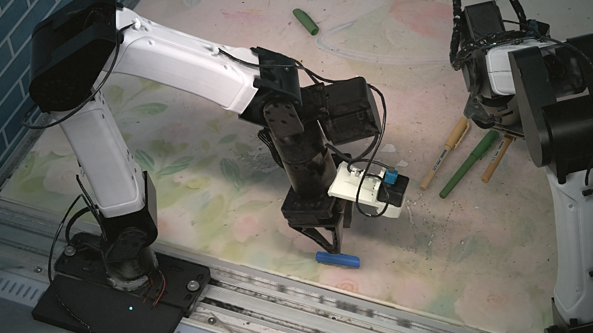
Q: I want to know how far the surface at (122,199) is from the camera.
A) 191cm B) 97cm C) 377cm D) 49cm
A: A) 191cm
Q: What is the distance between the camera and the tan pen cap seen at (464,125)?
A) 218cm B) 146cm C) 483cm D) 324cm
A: A) 218cm
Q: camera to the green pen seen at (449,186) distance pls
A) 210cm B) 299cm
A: A) 210cm
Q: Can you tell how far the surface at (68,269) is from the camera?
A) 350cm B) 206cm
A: B) 206cm
